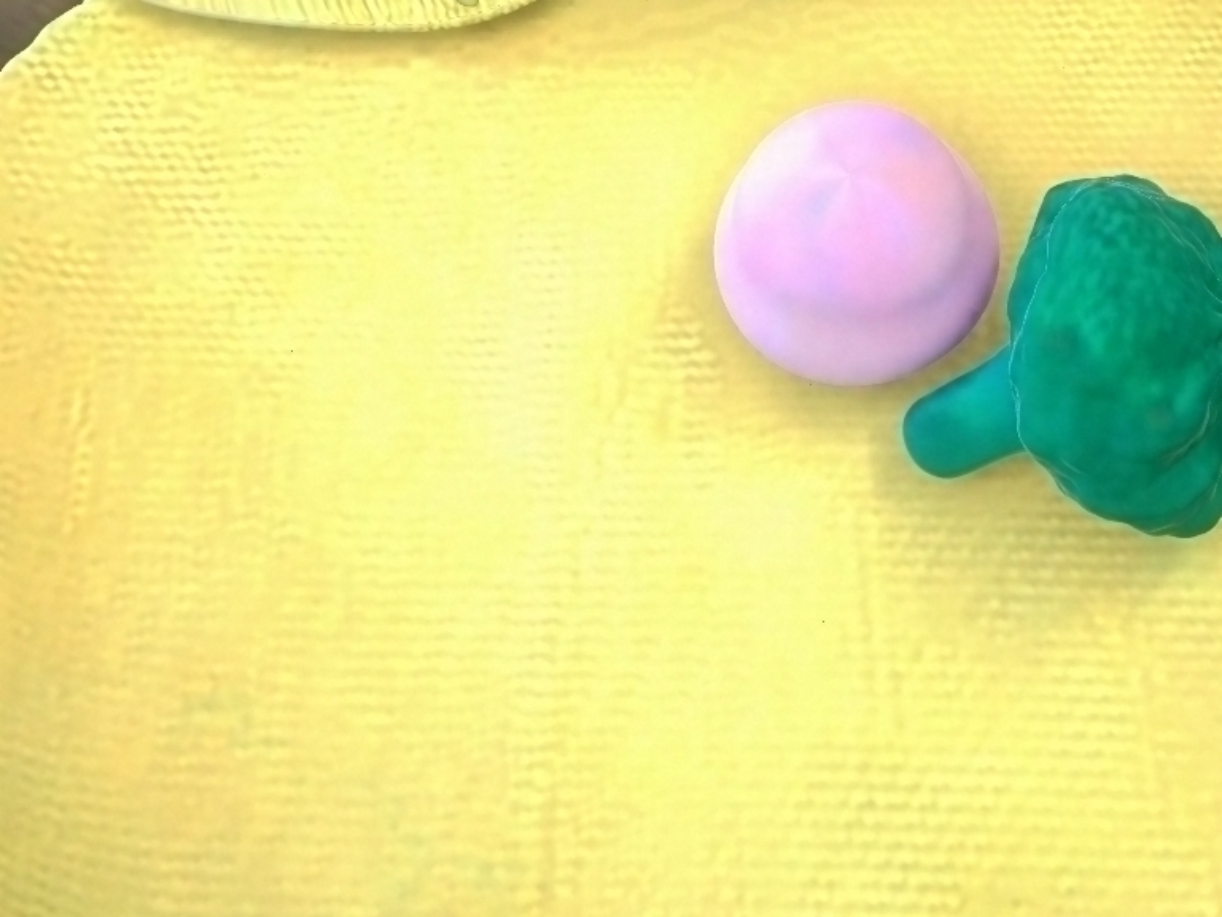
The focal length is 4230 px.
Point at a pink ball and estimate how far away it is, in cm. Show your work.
Position in the image: (856, 296)
Endpoints: (749, 158), (961, 340)
Span in the image = √((961 - 749)² + (340 - 158)²) = 279 px
Physical span ≈ 4.2 cm
Depth = focal length · physical span / span in the image = 4230 · 4.2 / 279 = 63.7 cm
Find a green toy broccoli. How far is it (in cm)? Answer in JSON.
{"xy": [1116, 376], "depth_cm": 59.9}
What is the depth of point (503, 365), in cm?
65.6
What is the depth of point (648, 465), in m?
0.649
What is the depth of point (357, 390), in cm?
65.6
